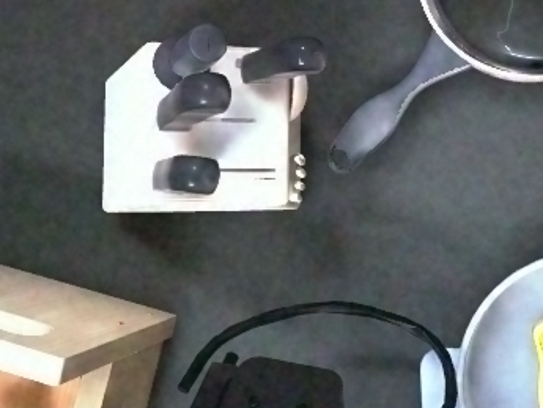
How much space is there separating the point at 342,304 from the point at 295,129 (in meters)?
0.114

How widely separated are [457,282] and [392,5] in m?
0.159

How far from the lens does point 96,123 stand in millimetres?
530

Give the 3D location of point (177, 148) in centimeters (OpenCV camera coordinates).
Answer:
(-3.9, -2.4, 37.8)

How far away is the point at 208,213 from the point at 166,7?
12.4cm

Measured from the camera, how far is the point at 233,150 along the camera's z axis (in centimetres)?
38.5

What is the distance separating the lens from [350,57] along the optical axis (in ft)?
1.603

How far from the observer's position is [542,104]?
45.9 cm

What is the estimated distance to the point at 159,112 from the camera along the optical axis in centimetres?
36.6

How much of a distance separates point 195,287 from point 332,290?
79mm

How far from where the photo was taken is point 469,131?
1.542 ft

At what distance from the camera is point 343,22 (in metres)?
0.490

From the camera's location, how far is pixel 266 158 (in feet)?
1.275

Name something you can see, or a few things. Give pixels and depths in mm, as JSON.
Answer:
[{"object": "kitchen knife", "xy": [188, 111], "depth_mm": 334}, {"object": "sharpening steel", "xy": [203, 41], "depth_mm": 326}]

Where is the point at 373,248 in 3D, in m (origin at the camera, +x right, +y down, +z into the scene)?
(0.057, 0.024, 0.485)
